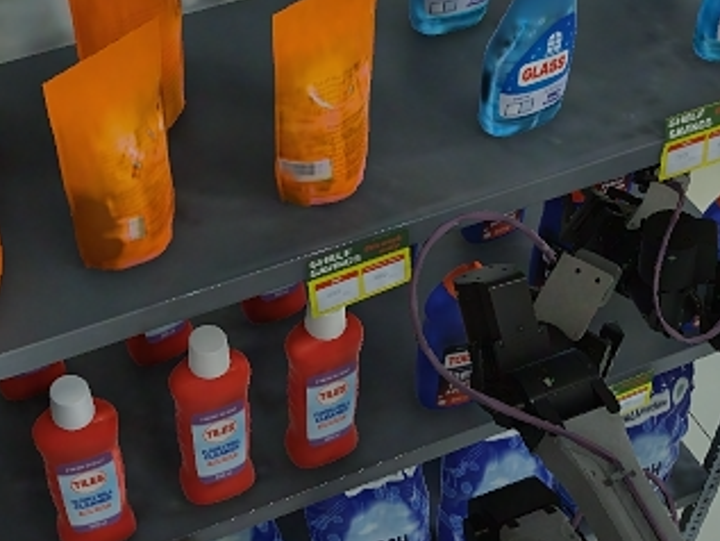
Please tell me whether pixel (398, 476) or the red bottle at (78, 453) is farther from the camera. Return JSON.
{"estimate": "pixel (398, 476)"}
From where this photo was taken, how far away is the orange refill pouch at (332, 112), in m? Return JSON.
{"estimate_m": 1.094}
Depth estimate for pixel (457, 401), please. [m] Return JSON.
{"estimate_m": 1.484}
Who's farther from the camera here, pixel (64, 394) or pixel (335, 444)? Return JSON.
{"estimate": "pixel (335, 444)"}
